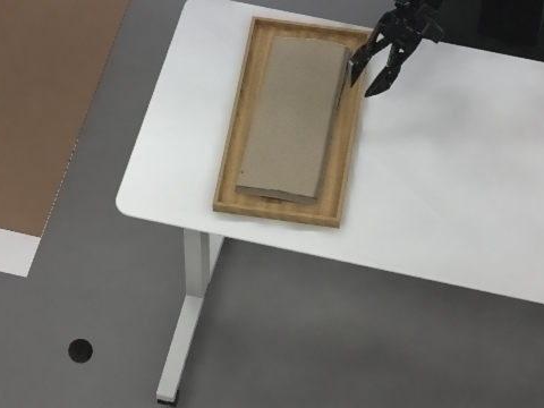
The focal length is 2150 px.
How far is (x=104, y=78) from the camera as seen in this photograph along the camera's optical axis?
5.549 metres

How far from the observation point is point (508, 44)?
5211 millimetres

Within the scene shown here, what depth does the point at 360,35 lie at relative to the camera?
4.616 meters

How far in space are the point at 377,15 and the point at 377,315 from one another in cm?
92.3

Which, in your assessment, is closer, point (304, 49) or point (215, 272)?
point (304, 49)

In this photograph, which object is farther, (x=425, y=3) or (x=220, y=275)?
(x=220, y=275)

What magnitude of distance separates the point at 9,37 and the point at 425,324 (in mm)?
1358

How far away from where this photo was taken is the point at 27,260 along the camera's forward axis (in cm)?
523.7

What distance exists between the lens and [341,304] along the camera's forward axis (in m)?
5.181

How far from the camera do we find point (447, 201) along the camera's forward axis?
172.87 inches

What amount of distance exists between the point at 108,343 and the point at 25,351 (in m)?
0.196

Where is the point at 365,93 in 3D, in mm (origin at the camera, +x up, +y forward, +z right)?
(229, 4451, 194)

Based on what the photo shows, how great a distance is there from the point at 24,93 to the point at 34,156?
0.663 ft

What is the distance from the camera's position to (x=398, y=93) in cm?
454.8

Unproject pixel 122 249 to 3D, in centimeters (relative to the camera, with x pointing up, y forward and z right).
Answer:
(-11.2, 525.9, -36.4)

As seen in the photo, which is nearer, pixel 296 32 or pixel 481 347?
pixel 296 32

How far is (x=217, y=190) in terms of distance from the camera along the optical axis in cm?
436.9

